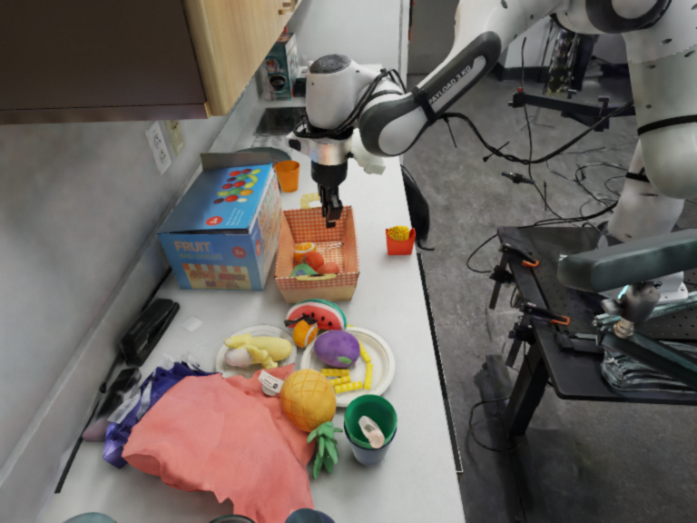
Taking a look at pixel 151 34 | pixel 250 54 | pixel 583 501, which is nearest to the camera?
pixel 151 34

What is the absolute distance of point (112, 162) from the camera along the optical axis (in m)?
0.824

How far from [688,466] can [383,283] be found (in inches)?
55.42

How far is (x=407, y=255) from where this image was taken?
104.6 centimetres

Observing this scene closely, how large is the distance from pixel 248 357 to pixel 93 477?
29.3cm

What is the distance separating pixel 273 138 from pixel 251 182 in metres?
0.711

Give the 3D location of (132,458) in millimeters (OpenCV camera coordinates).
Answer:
(-300, 274, 569)

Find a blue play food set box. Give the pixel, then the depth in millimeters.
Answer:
(232, 228), 850 millimeters

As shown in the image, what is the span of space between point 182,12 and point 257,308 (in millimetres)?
634

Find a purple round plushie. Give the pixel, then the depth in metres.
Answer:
[345, 354], 0.750 metres

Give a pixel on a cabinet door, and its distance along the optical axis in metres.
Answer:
(222, 23), 0.441 metres

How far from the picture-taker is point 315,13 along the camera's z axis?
2.286 metres

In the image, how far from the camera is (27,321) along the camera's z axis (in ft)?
1.999

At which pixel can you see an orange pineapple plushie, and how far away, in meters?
(305, 406), 0.641 meters

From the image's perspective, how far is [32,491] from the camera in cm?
59.6

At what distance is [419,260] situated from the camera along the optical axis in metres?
1.129

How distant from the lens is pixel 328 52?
241.5 cm

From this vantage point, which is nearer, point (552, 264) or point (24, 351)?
point (24, 351)

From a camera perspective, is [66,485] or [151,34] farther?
[66,485]

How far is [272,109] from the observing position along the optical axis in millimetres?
1869

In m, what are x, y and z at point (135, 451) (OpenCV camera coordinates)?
(-0.291, 0.260, 0.560)
